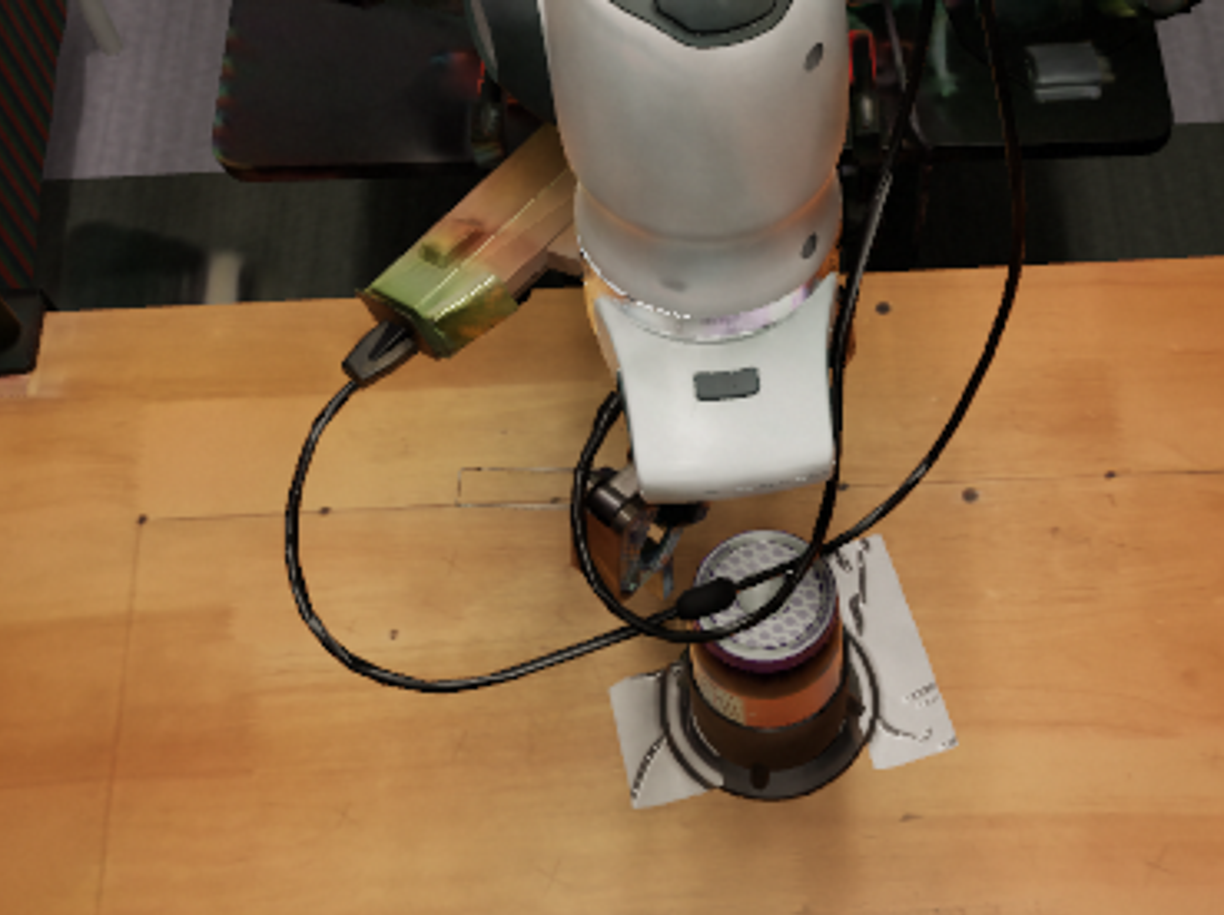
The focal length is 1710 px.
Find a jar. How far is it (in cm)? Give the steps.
Location: (751, 704)
Edge pixels: (700, 692), (838, 664)
Apparent span = sqrt((838 - 700)^2 + (692 - 664)^2) = 141 px
Physical span: about 6.8 cm
Depth = focal length * physical span / apparent span = 1710 * 6.8 / 141 = 82.5 cm
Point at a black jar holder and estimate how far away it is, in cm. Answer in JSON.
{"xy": [671, 757], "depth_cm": 87.3}
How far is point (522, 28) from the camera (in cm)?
50.7
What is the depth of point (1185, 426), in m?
0.955
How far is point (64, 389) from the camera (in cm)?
99.5
